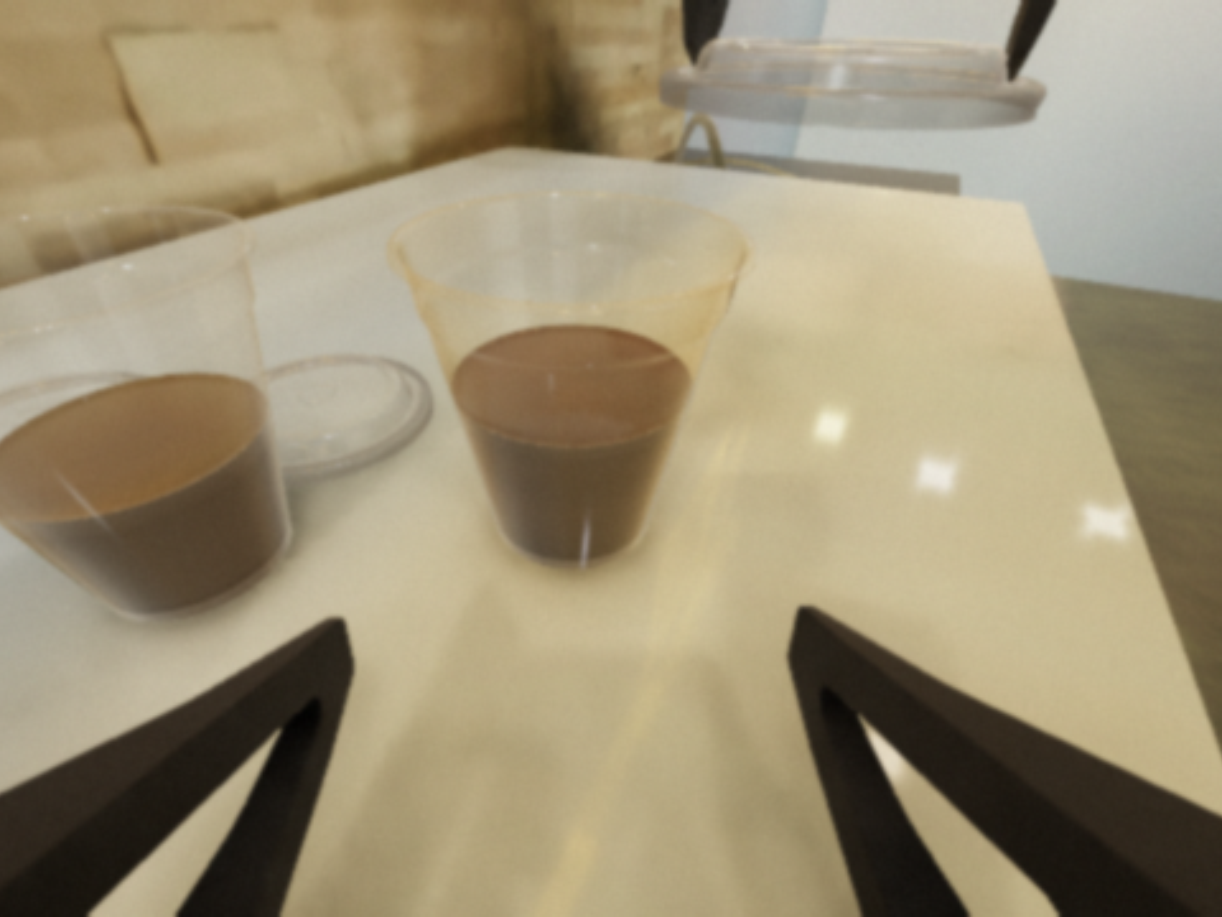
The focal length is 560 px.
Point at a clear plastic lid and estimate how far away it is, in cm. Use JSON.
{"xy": [915, 95], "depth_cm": 11.4}
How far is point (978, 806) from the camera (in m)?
0.06
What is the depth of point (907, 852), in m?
0.09
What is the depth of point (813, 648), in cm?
10.2
